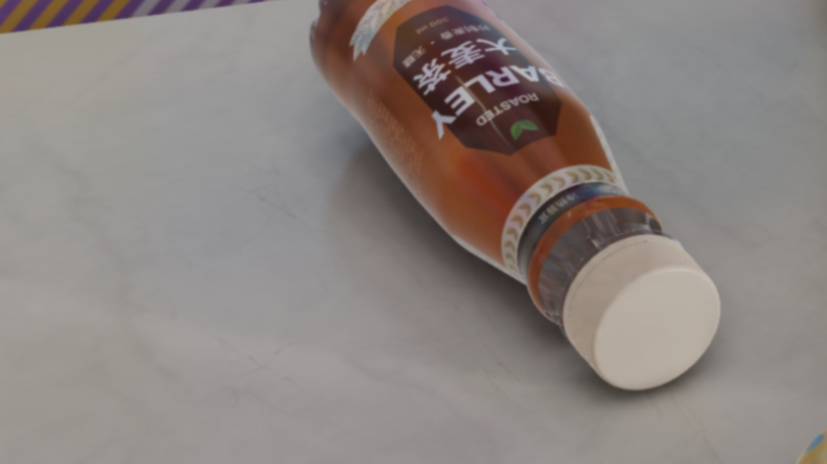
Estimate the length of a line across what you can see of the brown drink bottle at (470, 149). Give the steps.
Physical span: about 5.4 cm
Endpoints: (416, 198), (556, 72)
Span in pixels = sqrt((556 - 416)^2 + (198 - 72)^2) = 188 px
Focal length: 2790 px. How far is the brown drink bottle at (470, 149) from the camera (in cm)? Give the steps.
Distance = focal length * physical span / span in pixels = 2790 * 5.4 / 188 = 80.1 cm
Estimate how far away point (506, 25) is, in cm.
82.5
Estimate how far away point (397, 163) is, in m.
0.809
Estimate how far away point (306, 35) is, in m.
0.937
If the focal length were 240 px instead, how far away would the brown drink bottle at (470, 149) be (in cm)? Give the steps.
Distance = focal length * physical span / span in pixels = 240 * 5.4 / 188 = 6.9 cm
